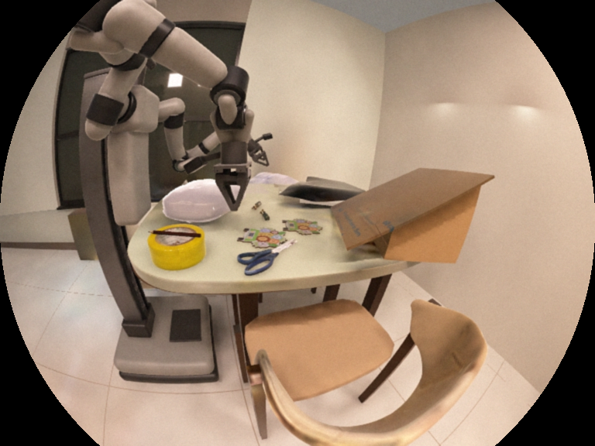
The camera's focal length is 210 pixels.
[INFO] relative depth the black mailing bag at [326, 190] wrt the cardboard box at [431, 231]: 372 millimeters
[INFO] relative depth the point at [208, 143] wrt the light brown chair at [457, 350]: 513 millimeters
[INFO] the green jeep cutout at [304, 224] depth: 580 millimeters
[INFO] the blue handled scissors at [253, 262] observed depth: 363 millimeters
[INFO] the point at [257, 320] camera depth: 575 millimeters
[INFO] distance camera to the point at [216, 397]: 611 millimeters
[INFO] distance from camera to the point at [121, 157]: 398 millimeters
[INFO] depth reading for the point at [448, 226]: 404 millimeters
